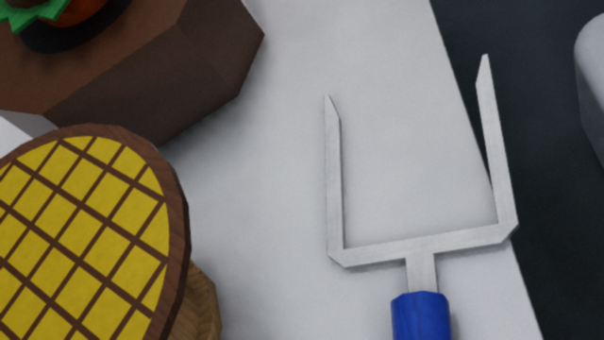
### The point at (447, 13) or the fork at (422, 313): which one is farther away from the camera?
the point at (447, 13)

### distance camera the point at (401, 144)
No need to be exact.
About 0.35 m.

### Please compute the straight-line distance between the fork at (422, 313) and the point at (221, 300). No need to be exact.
Estimated: 0.12 m.

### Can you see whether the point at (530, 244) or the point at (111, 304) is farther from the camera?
The point at (530, 244) is the more distant one.

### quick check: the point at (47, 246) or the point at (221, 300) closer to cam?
I'd say the point at (47, 246).

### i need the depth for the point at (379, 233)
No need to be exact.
Around 0.33 m.

